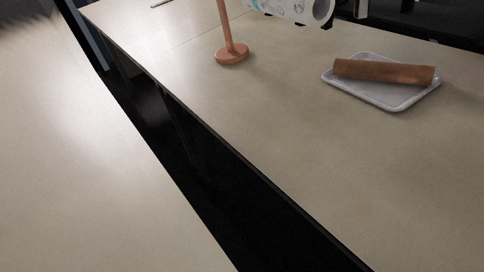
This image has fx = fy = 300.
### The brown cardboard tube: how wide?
Probably around 49 mm.

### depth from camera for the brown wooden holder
Maybe 1080 mm.

